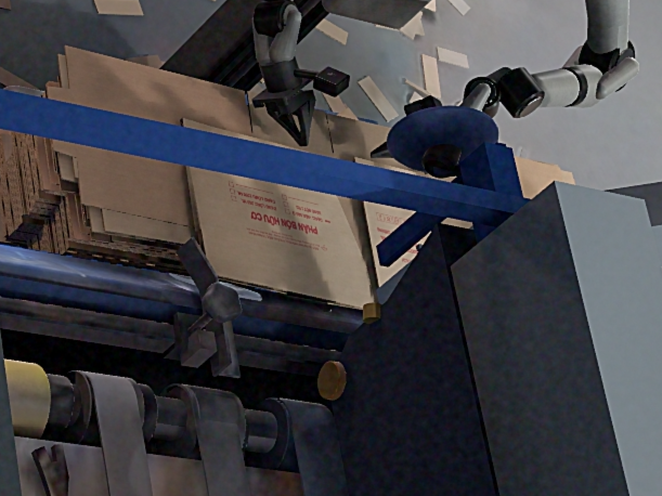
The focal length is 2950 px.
depth of the surface at <91, 96>
Use m. Tell me briefly.
The surface at <91, 96> sits about 4.36 m away.
How much distance separates the camera from the surface at <528, 185> in m? Tell me briefly.
Looks like 4.83 m.
Is the surface at <171, 3> further back in the scene than the brown cardboard sheet near <131, 225>?
Yes.
